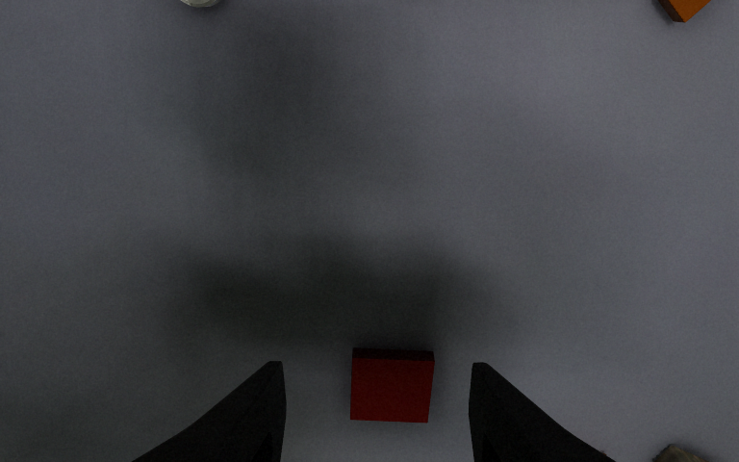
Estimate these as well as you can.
<question>fingers -> the point at (387,168): lateral, vertical, depth? I need it in cm.</question>
<answer>right 0.2cm; up 3.4cm; forward 4.6cm</answer>
<question>fingers -> the point at (259,130): lateral, vertical, depth? I need it in cm.</question>
<answer>left 3.1cm; up 4.5cm; forward 4.6cm</answer>
<question>fingers -> the point at (537,168): lateral, vertical, depth? I need it in cm.</question>
<answer>right 4.3cm; up 3.5cm; forward 4.6cm</answer>
<question>I need the distance from the fingertips to the red square tile near (383,372). I need it in cm.</question>
<answer>around 5.0cm</answer>
